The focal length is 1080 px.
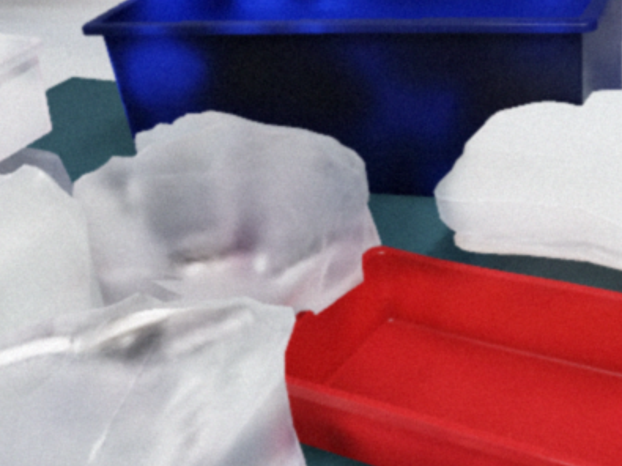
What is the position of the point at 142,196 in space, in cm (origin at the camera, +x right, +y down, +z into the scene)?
(-11.7, -2.6, 75.0)

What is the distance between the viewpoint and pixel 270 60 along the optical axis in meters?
0.985

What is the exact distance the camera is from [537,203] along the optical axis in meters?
0.766

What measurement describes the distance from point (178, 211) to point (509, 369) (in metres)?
0.250

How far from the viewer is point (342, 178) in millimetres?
785

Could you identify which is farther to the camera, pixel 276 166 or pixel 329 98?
pixel 329 98

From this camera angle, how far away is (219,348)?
1.740 feet

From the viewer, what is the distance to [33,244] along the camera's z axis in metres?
0.676

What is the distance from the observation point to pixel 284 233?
27.23 inches

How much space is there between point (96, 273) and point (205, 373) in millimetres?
239

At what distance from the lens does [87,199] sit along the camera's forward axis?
746mm

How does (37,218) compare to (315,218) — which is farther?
(315,218)

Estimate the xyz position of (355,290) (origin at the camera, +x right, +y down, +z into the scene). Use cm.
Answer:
(3.2, 4.1, 78.1)

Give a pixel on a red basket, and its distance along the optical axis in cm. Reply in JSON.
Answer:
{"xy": [405, 356], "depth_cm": 77.5}

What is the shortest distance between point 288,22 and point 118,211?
292 millimetres

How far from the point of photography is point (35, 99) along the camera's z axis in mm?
833

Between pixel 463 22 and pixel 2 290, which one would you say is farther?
pixel 463 22

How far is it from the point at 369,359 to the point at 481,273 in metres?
0.101
